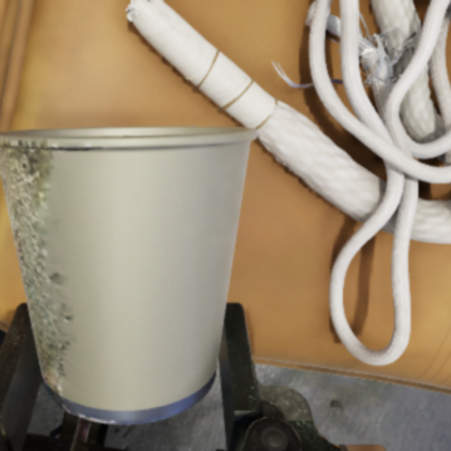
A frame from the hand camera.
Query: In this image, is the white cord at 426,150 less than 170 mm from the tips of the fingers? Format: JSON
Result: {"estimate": true}
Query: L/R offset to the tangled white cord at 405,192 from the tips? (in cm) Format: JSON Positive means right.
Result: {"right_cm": 10.6}
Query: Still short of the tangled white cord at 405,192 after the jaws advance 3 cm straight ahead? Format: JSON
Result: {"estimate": true}
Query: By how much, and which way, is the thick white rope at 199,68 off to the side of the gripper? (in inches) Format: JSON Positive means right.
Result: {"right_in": 0.9}
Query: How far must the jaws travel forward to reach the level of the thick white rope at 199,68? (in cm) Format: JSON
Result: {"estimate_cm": 6.2}
